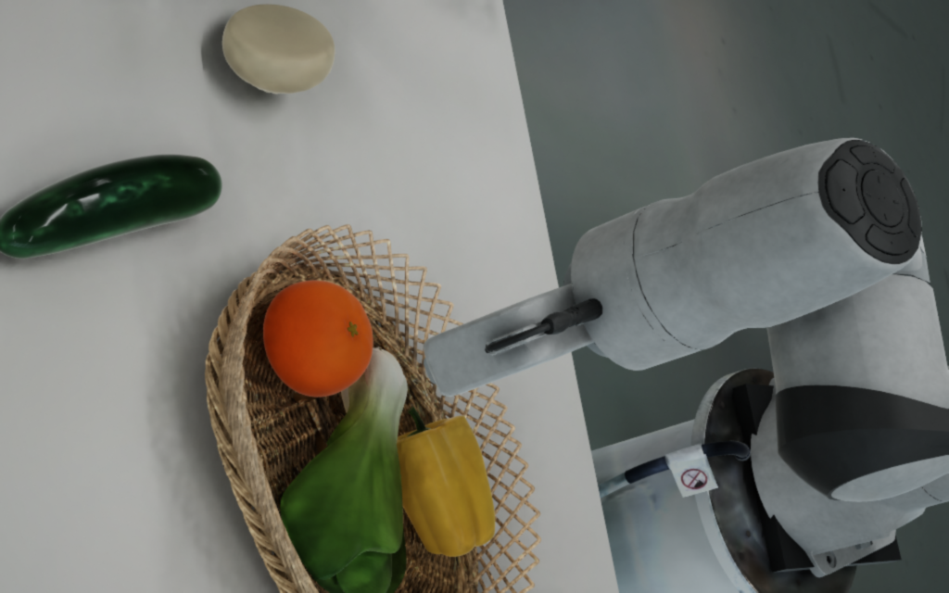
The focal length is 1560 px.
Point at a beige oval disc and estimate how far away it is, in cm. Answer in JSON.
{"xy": [300, 62], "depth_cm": 107.4}
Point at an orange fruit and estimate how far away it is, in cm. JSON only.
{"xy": [321, 314], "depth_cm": 99.3}
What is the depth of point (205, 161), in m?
1.02
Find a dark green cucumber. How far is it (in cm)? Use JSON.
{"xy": [34, 228], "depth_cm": 91.4}
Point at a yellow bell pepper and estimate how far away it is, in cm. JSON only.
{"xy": [447, 469], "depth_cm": 105.2}
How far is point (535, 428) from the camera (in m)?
1.22
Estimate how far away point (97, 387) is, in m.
0.95
